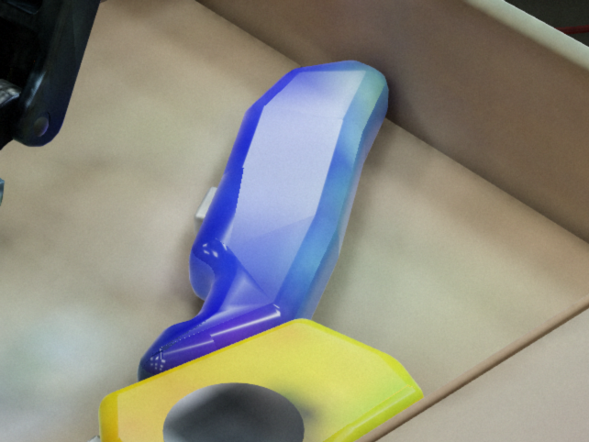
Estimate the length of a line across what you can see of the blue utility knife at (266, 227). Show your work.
Physical size ≈ 3.9 cm
Edges: (200, 203), (339, 255)
Apparent size = √((339 - 200)² + (255 - 203)²) = 148 px
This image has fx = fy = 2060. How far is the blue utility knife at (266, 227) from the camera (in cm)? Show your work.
Depth = focal length × physical size / apparent size = 2060 × 3.9 / 148 = 54.3 cm
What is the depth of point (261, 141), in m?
0.547
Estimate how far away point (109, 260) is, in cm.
53.6
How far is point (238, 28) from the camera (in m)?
0.627
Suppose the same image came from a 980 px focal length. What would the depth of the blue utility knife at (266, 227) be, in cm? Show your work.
Depth = focal length × physical size / apparent size = 980 × 3.9 / 148 = 25.8 cm
